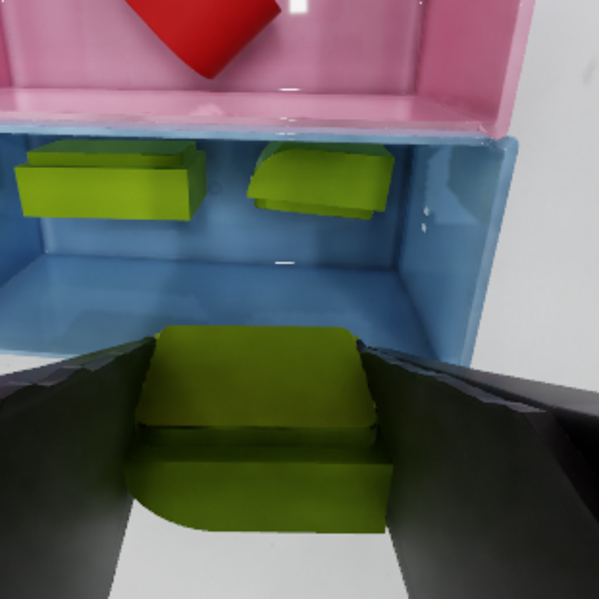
dist the yellowish green toy brick near column 255, row 461 to the spot at pixel column 91, row 505:
26 millimetres
closer one (the spot at pixel column 549, row 218, the spot at pixel column 266, row 370):
the spot at pixel column 266, row 370
the yellowish green toy brick near column 255, row 461 z-depth:
80 millimetres
sensor-to-spot at pixel column 91, row 505 distance:
64 millimetres
